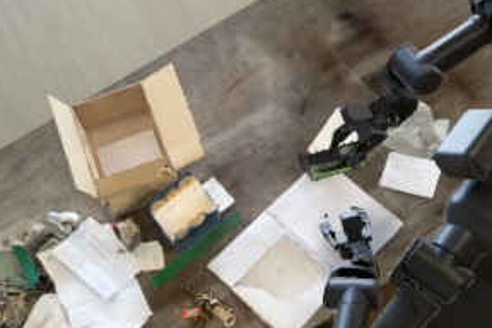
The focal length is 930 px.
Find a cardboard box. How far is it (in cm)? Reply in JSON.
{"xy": [171, 134], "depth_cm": 251.3}
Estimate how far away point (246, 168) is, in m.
2.62
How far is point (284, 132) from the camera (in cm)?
263.9
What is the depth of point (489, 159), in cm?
182.8
